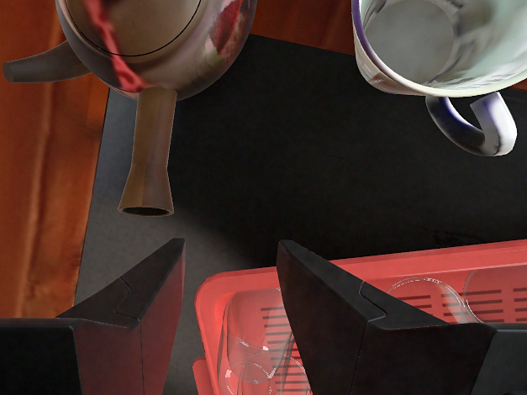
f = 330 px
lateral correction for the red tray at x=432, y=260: 104 mm right.
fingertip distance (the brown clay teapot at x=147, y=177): 72 mm.
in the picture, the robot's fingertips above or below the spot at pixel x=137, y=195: Below.
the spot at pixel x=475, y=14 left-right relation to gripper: Right.
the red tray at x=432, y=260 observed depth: 165 mm.
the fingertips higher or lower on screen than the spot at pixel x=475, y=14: Lower.
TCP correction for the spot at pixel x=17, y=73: 114 mm left, 58 mm up.
